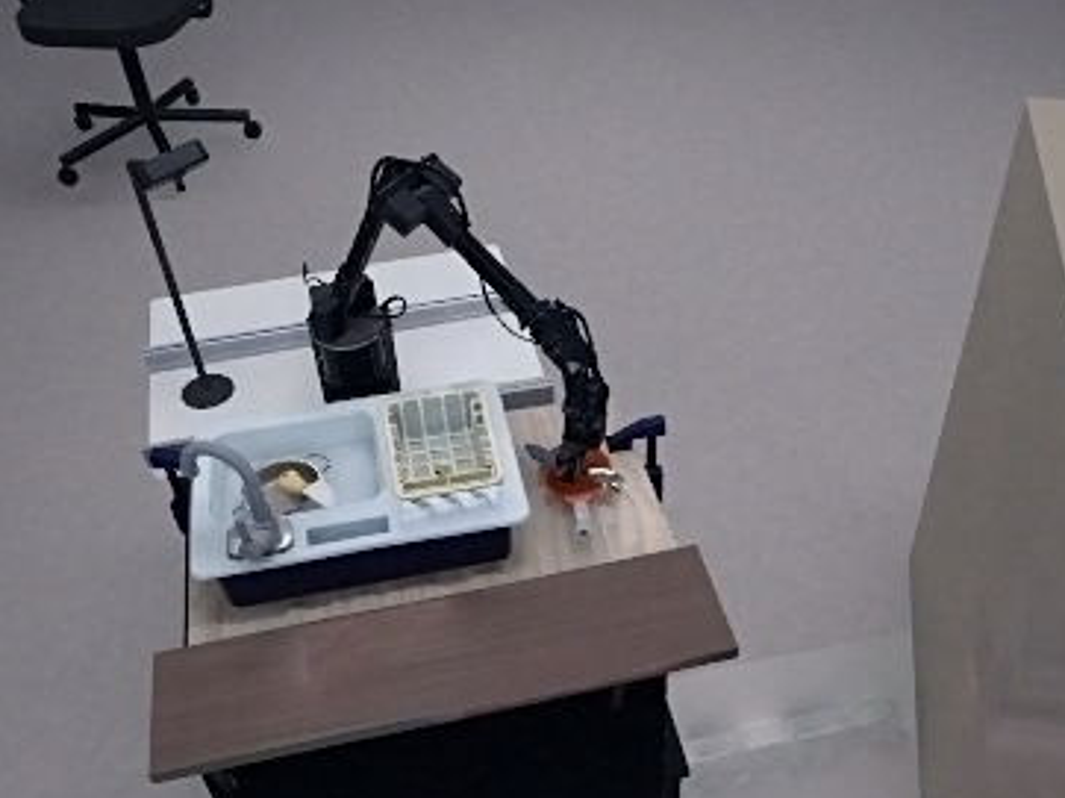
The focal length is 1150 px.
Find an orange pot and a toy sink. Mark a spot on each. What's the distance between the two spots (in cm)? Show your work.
Orange pot: at (583, 490), depth: about 148.5 cm
Toy sink: at (407, 543), depth: about 133.4 cm
Offset across the image: about 21.5 cm
Depth offset = 148.5 - 133.4 = 15.1 cm
Distance = sqrt(offset across the image^2 + depth offset^2) = sqrt(21.5^2 + 15.1^2) = 26.3 cm
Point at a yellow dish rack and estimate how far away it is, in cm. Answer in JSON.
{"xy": [413, 487], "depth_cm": 138.7}
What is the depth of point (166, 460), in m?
1.508
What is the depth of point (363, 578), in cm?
136.3
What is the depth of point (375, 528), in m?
1.362
